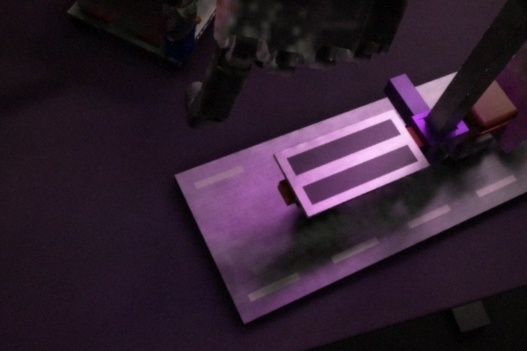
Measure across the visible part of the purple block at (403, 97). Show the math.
Actual span ≈ 1.9 cm
Endpoints: (393, 105), (416, 89)
Apparent span = sqrt((416 - 393)^2 + (105 - 89)^2) = 28 px
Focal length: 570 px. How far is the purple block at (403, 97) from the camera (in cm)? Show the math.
Distance from the camera = focal length * actual span / apparent span = 570 * 1.9 / 28 = 38.7 cm
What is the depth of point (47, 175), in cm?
38.9
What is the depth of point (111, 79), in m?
0.429
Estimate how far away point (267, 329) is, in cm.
36.3
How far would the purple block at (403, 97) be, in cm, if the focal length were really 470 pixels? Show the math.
Distance from the camera = focal length * actual span / apparent span = 470 * 1.9 / 28 = 31.9 cm
